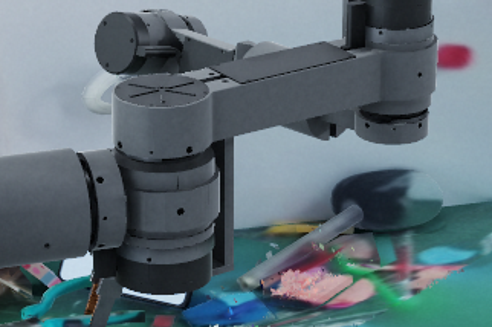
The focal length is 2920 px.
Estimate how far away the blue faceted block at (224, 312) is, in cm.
327.6
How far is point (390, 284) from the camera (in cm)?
326.2
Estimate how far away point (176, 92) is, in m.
2.447
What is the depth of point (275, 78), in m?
2.482
